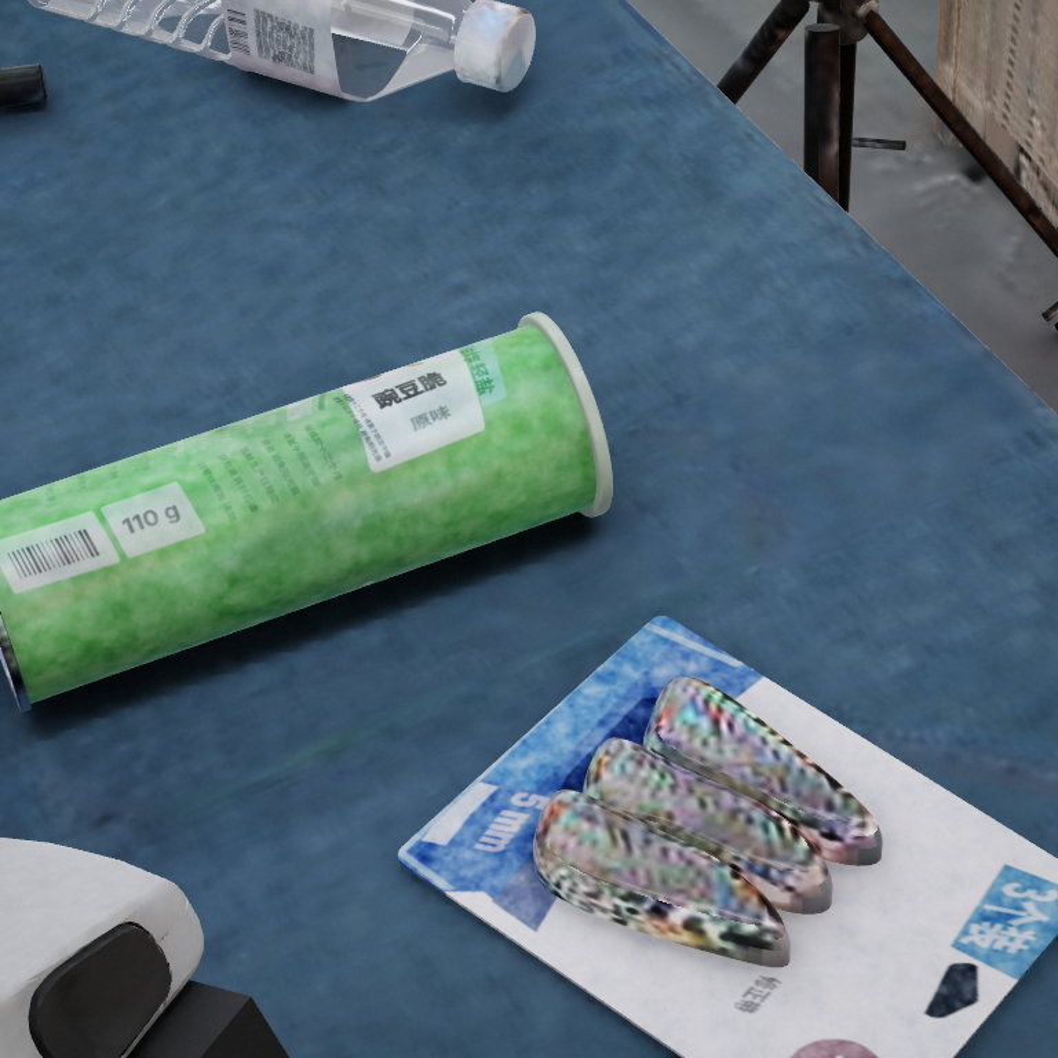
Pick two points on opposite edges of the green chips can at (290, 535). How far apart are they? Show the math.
Actual size ≈ 6.3 cm
Edge pixels: (248, 417), (315, 603)
Size in pixels = √((315 − 248)² + (603 − 417)²) = 198 px
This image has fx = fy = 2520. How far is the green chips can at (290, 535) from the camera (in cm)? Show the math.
Depth = focal length × actual size ÷ size in pixels = 2520 × 6.3 ÷ 198 = 80.2 cm
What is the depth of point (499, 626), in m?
0.823
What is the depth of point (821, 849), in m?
0.747
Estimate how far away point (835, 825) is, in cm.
74.0
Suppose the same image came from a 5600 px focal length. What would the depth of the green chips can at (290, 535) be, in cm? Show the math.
Depth = focal length × actual size ÷ size in pixels = 5600 × 6.3 ÷ 198 = 178.2 cm
